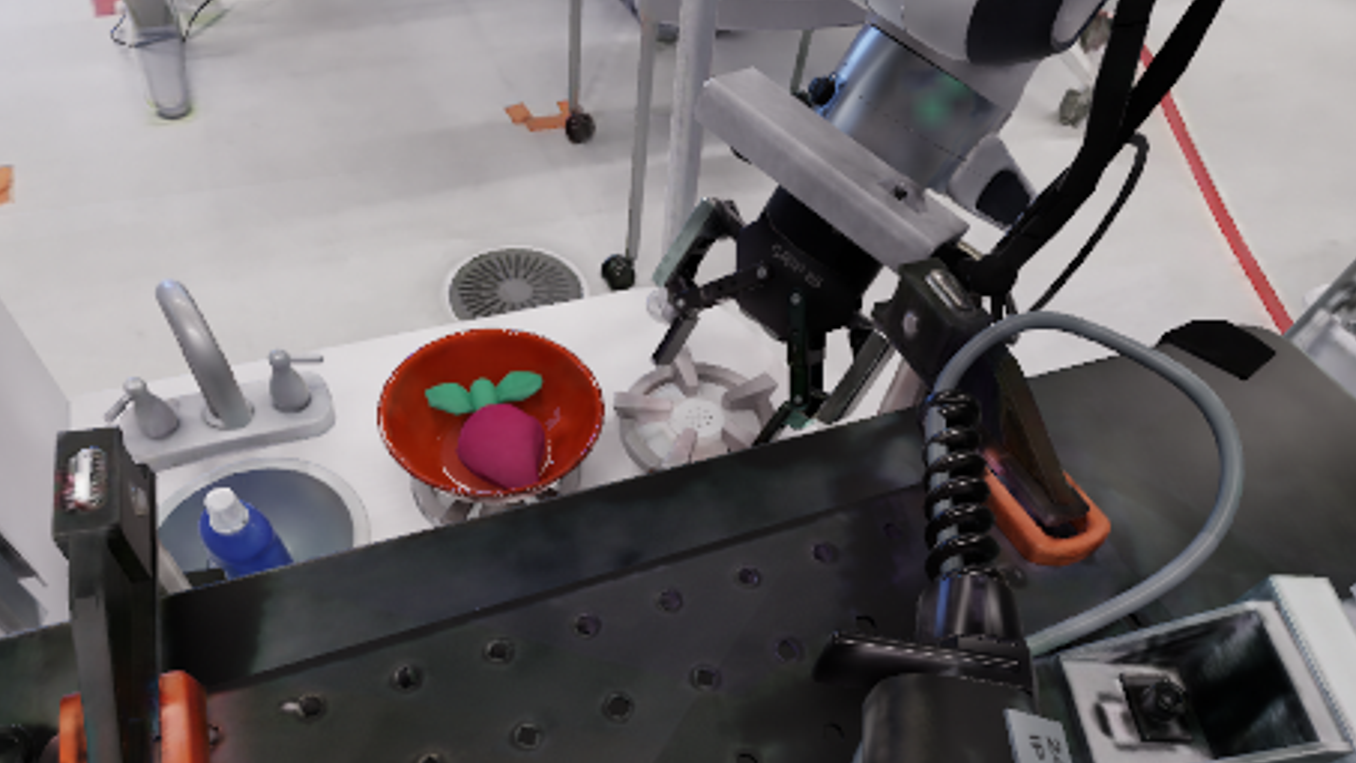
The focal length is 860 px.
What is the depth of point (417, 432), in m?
0.64
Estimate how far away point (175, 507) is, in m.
0.64
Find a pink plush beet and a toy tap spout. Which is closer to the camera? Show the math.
Pink plush beet: pixel (516, 435), depth ≈ 60.0 cm
Toy tap spout: pixel (211, 369), depth ≈ 53.3 cm
Compare the depths: 53.3 < 60.0
Closer: toy tap spout
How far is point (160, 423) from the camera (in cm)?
64.1
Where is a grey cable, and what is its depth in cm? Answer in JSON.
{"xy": [980, 345], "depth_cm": 25.3}
